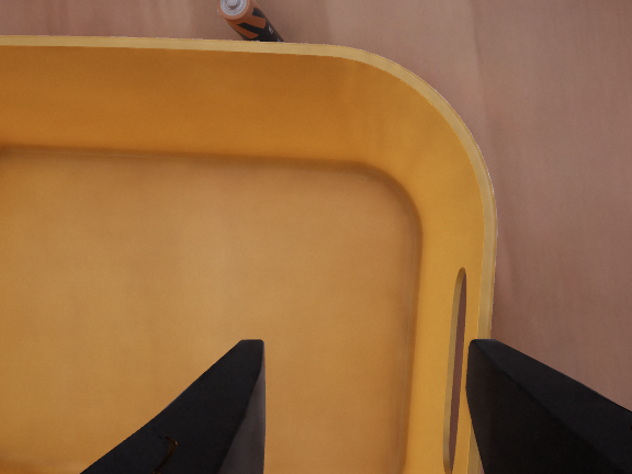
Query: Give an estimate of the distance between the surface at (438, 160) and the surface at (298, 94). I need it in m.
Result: 0.039 m
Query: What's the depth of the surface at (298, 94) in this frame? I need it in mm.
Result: 180 mm
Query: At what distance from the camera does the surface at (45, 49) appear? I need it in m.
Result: 0.171 m
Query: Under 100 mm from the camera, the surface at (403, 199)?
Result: no
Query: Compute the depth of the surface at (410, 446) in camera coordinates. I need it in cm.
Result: 21.5 cm
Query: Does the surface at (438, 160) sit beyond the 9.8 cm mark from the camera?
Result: yes
